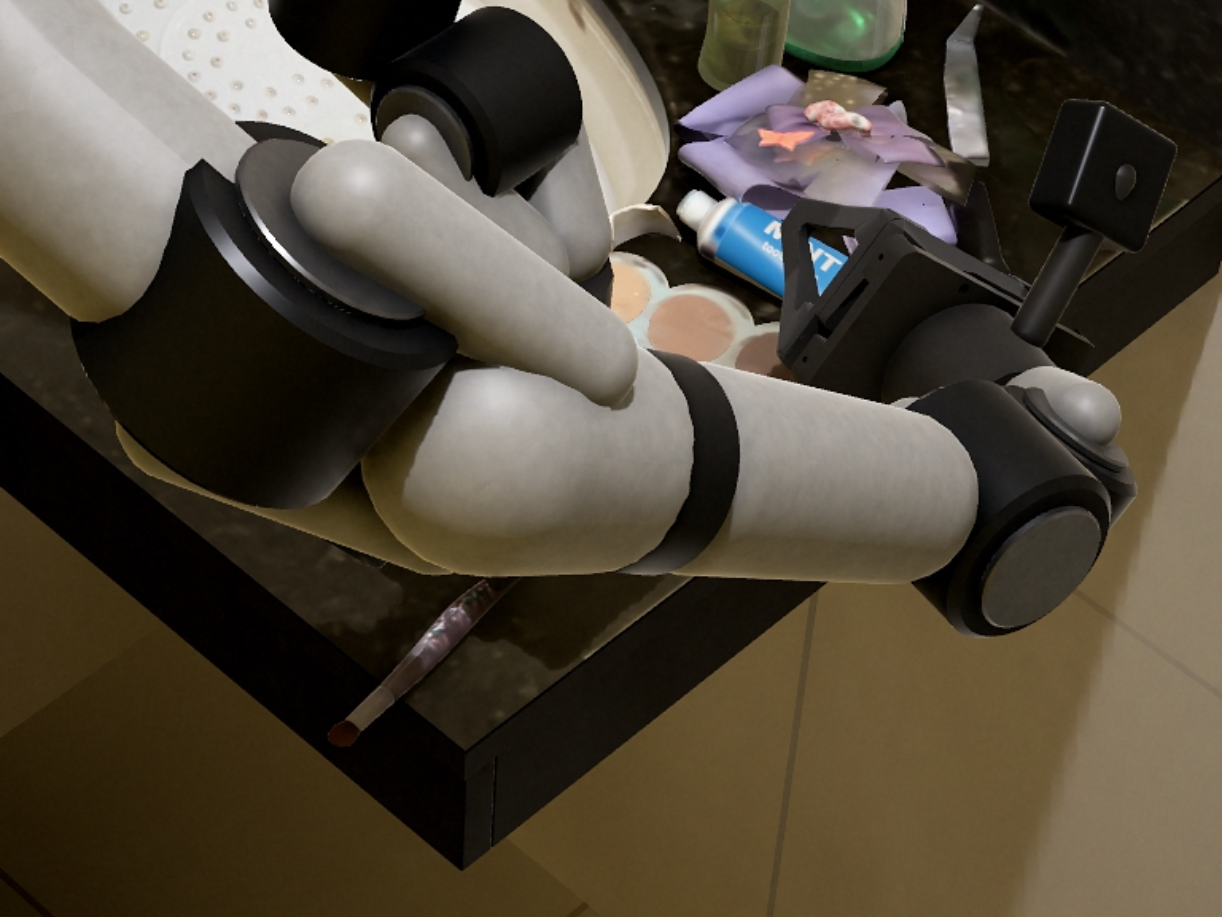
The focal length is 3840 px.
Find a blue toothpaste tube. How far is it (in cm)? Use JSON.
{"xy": [727, 241], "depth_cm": 153.5}
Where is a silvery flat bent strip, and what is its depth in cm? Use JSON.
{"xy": [957, 97], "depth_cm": 162.2}
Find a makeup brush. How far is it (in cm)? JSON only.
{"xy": [400, 678], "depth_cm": 139.0}
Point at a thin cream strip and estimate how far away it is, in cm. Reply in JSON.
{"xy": [642, 215], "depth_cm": 155.2}
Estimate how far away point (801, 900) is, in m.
2.236
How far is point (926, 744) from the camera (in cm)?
205.3
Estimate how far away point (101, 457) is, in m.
1.467
